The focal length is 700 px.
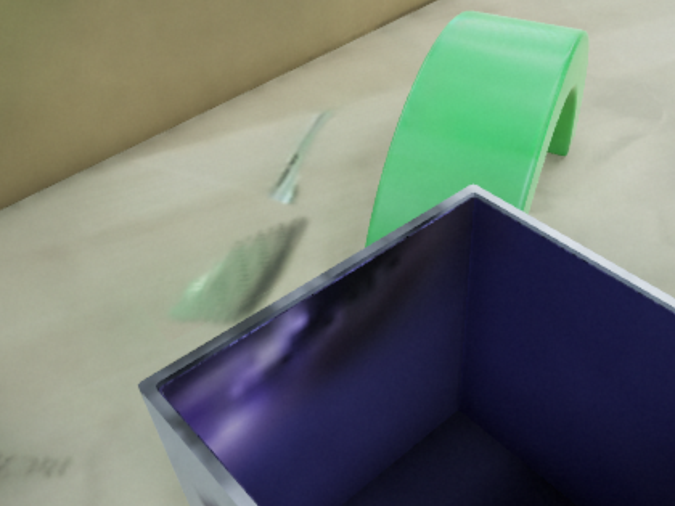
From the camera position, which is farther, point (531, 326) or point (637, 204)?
point (637, 204)

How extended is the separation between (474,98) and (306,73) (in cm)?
17.2

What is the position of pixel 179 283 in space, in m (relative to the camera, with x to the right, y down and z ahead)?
(-0.053, 0.011, 0.240)

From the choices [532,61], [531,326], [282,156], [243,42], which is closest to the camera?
[531,326]

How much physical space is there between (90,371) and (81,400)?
11mm

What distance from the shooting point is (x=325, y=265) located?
0.798 ft

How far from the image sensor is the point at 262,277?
0.24 m

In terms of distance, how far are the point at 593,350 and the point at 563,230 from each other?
0.12 meters

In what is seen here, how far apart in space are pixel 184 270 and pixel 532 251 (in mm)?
141

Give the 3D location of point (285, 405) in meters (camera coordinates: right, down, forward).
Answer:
(-0.010, 0.030, 0.135)

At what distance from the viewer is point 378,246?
0.434 feet

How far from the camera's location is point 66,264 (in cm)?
25.0

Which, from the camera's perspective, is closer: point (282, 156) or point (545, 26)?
point (545, 26)

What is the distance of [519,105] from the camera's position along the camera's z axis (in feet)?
0.62

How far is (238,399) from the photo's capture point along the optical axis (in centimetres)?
12.5

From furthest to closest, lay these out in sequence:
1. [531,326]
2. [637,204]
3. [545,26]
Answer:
[637,204], [545,26], [531,326]

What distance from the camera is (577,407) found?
15.0cm

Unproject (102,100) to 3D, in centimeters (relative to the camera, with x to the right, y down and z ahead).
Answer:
(-9.2, -6.0, 28.5)

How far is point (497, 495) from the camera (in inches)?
6.76

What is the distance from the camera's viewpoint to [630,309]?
12.4 centimetres

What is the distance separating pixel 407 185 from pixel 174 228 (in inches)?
4.16

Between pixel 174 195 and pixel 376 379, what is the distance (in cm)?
15.3

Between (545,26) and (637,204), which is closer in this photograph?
(545,26)
